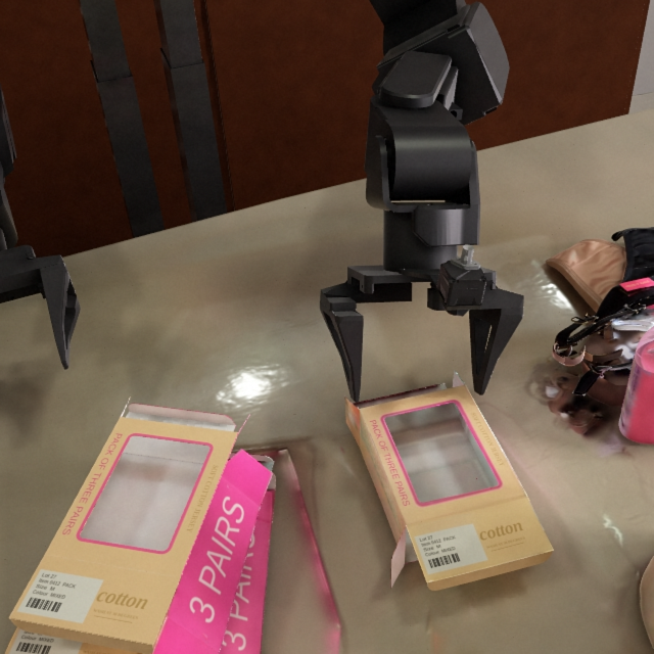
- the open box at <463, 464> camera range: 0.648 m
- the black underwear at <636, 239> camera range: 0.860 m
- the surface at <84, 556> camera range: 0.537 m
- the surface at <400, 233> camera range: 0.637 m
